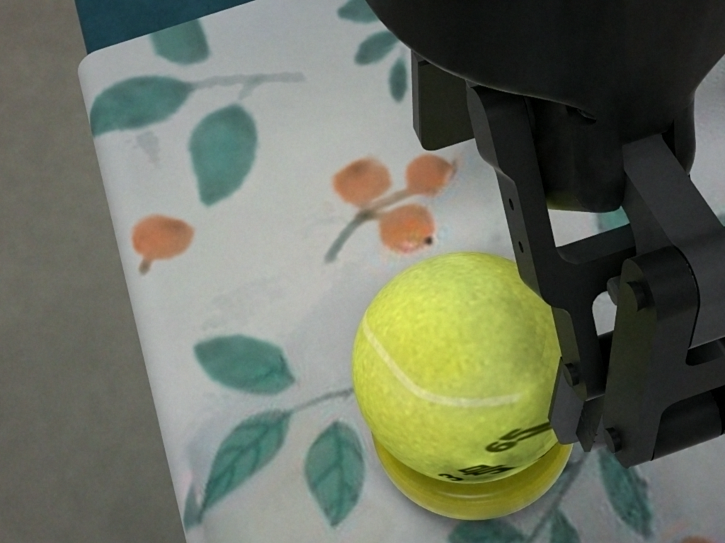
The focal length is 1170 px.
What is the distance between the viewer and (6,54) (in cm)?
146.8

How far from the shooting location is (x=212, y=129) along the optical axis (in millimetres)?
457

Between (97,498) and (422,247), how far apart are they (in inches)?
32.64

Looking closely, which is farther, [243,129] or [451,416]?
[243,129]

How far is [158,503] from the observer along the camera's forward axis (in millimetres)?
1155

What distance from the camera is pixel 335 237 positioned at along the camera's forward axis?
426mm

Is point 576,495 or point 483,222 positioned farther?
point 483,222

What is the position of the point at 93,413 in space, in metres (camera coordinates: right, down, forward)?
(-0.278, 0.146, 1.210)

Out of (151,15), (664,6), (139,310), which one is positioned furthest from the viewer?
(151,15)

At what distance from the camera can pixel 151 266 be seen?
0.43 meters

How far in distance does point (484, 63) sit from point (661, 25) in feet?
0.09

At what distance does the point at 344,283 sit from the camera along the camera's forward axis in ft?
1.37

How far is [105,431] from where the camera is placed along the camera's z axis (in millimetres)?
1199

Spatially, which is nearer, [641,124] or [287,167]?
[641,124]

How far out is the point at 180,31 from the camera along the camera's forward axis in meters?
0.48

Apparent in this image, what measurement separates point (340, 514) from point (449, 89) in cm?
14.7

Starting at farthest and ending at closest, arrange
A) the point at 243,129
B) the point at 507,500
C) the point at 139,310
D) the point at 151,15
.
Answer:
the point at 151,15
the point at 243,129
the point at 139,310
the point at 507,500

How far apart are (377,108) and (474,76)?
0.27 metres

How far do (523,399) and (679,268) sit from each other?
0.437ft

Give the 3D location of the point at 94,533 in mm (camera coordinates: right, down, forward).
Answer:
(-262, 256, 1146)

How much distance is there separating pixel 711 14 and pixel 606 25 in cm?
1.8

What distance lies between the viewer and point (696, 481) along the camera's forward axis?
1.210ft

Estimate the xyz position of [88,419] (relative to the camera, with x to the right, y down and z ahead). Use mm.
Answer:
(-282, 153, 1207)
